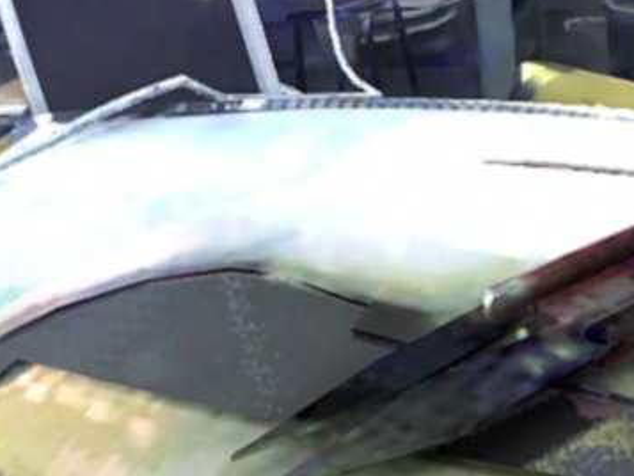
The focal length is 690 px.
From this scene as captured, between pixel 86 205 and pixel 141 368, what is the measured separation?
7.5 cm

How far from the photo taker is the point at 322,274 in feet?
0.433

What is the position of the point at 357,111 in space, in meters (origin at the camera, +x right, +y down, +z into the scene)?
(0.012, -0.037, 0.198)

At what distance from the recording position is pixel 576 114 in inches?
6.96

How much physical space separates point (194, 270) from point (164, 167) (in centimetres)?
5.8

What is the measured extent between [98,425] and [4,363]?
0.119 ft

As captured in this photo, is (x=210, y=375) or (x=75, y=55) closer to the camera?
(x=210, y=375)

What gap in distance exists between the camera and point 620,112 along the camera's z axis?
17.5 centimetres

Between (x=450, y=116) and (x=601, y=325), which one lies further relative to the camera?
(x=450, y=116)

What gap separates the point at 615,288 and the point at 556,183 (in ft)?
0.158

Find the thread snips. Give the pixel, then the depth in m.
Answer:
[618,270], 0.106 m

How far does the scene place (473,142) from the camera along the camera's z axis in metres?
0.169

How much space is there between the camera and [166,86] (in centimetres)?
23.8

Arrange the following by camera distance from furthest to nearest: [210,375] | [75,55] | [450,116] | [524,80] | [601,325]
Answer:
[524,80] > [75,55] > [450,116] > [210,375] > [601,325]

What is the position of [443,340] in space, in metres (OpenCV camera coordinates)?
(0.019, 0.015, 0.101)

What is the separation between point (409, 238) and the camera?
13.7 centimetres

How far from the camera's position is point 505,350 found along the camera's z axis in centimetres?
9.5

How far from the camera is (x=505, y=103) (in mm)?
189
